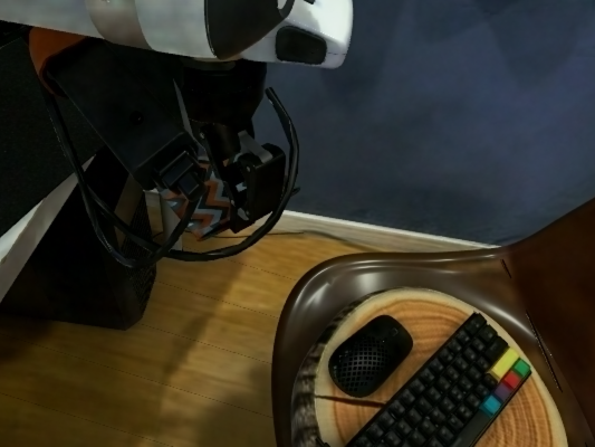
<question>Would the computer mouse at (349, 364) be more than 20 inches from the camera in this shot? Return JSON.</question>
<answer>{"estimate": true}</answer>
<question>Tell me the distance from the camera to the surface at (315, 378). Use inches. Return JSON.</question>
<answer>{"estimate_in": 26.4}</answer>
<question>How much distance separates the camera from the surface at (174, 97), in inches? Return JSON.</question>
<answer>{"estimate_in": 12.2}</answer>
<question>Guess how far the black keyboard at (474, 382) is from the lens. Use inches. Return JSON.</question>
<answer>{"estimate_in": 26.5}</answer>
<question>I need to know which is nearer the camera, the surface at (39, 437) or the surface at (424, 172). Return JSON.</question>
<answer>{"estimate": "surface at (39, 437)"}</answer>
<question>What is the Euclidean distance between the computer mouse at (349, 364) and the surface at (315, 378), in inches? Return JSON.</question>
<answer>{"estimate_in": 1.7}</answer>
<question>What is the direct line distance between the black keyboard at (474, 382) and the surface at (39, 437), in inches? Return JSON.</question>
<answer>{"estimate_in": 34.3}</answer>
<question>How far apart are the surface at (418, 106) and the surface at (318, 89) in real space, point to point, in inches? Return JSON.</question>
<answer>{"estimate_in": 8.0}</answer>
